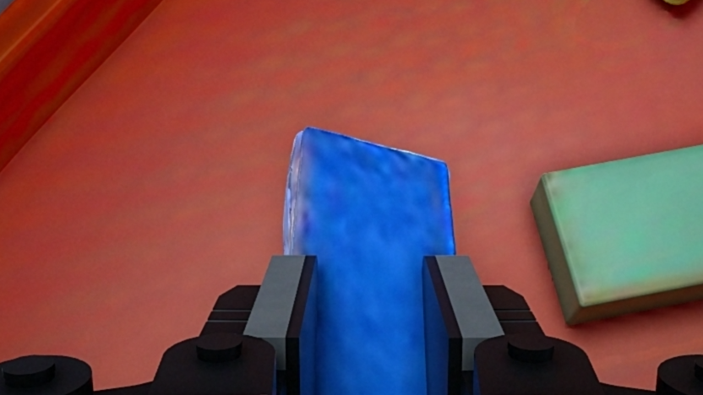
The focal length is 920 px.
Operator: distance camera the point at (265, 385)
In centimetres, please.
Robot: 9
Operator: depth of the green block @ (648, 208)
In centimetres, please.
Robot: 18
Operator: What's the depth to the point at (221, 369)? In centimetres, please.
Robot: 9
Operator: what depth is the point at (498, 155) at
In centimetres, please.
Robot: 20
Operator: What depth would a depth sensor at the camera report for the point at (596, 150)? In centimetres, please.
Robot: 21
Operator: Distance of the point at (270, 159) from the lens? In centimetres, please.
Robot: 20
